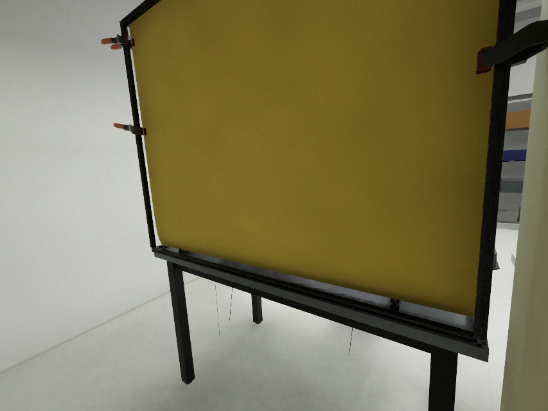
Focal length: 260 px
1. Given the point at (446, 410) and the point at (412, 71), return the one farther from the camera.
The point at (446, 410).
2. Need depth of the point at (459, 206) from the camera.
Around 53.9cm.
3. Camera distance of the point at (184, 364)?
Around 129.7cm.
